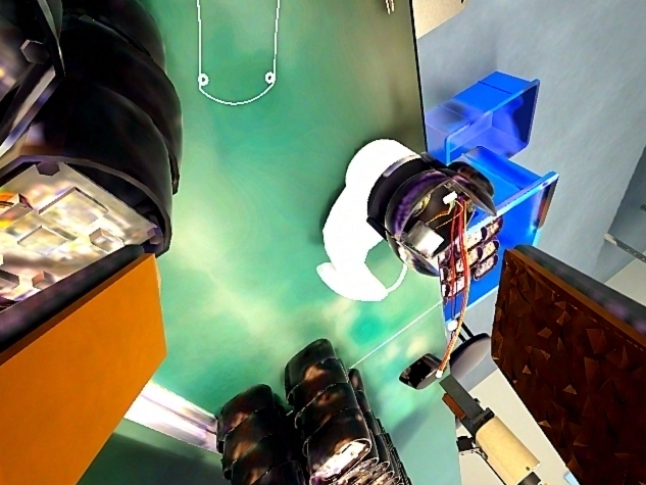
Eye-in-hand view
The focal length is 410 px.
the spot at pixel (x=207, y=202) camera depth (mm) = 316
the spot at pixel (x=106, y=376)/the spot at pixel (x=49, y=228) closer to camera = spot at pixel (x=106, y=376)
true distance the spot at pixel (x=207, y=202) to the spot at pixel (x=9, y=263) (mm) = 182
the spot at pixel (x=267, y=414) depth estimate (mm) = 492
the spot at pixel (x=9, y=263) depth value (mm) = 139
